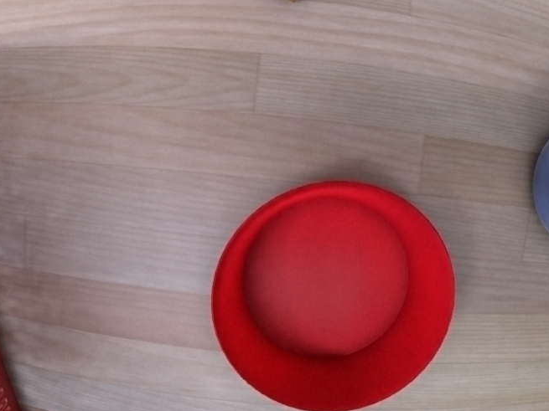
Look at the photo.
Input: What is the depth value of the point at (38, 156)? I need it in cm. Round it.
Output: Around 25 centimeters.
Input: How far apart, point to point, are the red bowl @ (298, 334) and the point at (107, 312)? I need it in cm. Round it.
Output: I'd say 12 centimeters.
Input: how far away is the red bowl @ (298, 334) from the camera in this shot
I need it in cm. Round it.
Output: Depth: 25 centimeters.
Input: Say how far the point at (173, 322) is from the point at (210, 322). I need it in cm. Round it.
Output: Close to 2 centimeters.
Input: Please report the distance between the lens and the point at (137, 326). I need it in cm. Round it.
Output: 26 centimeters or so.
